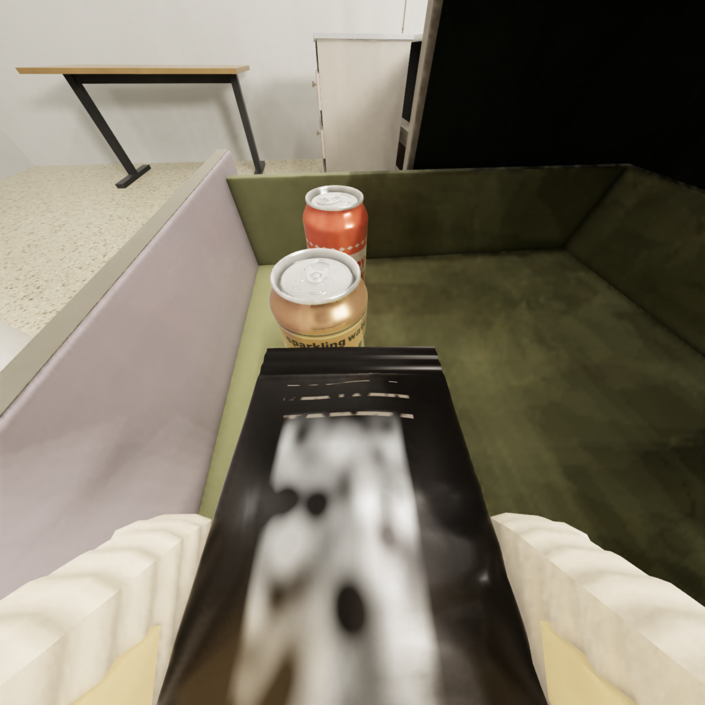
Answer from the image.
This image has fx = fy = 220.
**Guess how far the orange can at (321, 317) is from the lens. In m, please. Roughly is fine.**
0.12

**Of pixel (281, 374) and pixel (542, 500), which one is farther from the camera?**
pixel (542, 500)

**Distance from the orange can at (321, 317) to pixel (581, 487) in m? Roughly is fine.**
0.23

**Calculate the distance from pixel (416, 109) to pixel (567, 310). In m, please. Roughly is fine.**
0.30

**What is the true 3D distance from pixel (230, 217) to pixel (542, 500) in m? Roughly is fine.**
0.40

